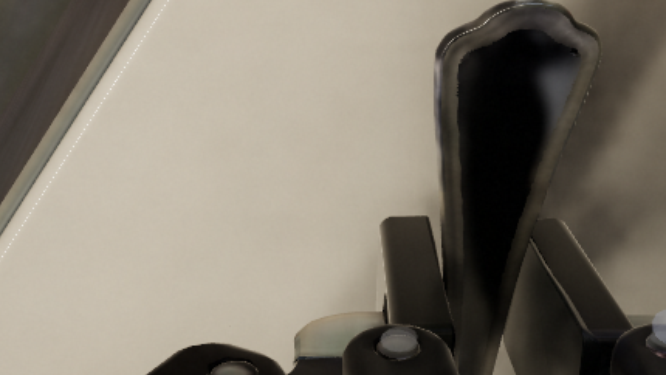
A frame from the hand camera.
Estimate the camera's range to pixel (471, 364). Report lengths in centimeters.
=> approx. 17.0 centimeters
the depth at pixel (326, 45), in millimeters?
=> approx. 178 millimeters
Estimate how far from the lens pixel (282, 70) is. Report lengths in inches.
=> approx. 7.1 inches
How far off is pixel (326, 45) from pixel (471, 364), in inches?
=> approx. 2.1 inches
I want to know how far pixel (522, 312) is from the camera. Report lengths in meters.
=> approx. 0.163 meters
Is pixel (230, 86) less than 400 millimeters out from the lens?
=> yes
